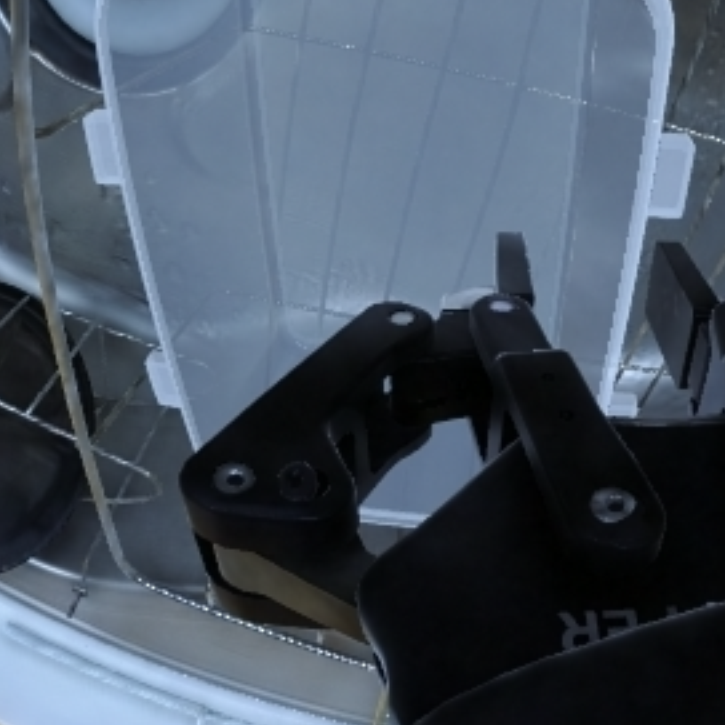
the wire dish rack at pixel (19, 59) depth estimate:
122 mm
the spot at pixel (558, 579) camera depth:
77 mm
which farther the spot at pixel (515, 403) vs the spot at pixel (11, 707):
The spot at pixel (11, 707)
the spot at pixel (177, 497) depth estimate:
330 mm
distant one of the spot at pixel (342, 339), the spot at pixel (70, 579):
The spot at pixel (70, 579)
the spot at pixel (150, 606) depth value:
300 mm
